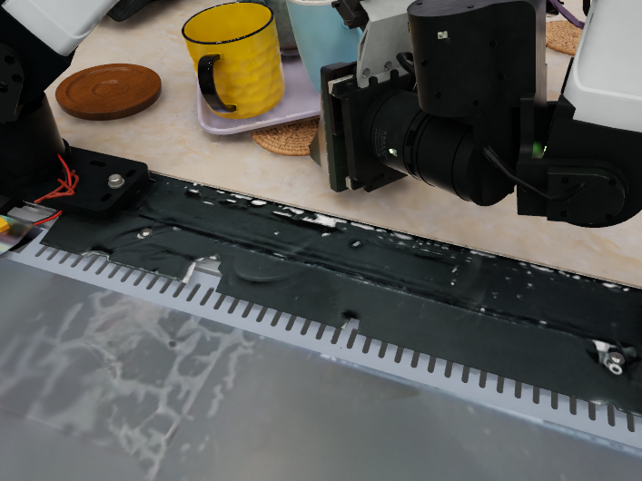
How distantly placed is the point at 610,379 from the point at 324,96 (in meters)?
0.274

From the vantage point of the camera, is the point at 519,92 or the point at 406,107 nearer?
the point at 519,92

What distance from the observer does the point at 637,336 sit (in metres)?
0.370

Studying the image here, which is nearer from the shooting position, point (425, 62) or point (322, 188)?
point (425, 62)

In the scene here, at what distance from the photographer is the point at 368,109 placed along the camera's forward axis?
394mm

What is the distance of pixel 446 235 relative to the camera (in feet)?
1.430

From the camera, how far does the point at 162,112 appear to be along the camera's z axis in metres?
0.561

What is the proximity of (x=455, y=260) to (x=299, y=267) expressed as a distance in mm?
122

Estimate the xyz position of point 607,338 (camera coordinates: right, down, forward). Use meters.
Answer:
(0.193, 0.066, 0.363)

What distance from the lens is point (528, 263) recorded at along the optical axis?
41.7 centimetres

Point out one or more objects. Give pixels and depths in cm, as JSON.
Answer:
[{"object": "yellow cup", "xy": [232, 53], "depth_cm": 48.3}]

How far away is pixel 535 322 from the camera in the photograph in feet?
1.217

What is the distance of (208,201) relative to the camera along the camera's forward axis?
1.515ft

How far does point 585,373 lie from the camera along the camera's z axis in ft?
1.125

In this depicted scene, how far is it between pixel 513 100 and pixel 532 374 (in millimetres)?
171

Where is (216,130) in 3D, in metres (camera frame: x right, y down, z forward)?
(-0.100, -0.106, 0.509)

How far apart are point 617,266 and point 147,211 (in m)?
0.380

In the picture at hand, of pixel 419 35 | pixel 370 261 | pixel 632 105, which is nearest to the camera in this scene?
pixel 632 105
